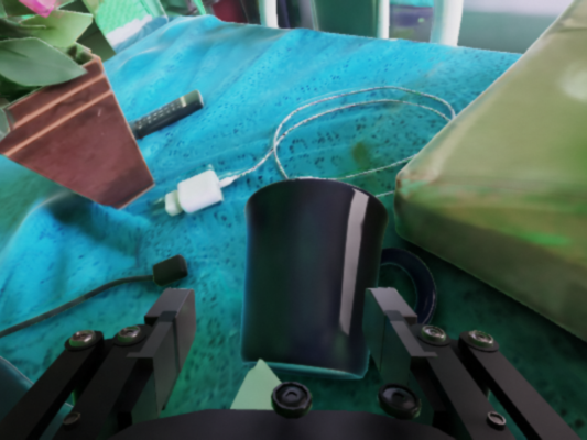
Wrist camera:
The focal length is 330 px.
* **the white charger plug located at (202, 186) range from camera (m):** 0.34
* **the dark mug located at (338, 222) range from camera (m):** 0.19
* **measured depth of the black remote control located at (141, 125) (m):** 0.48
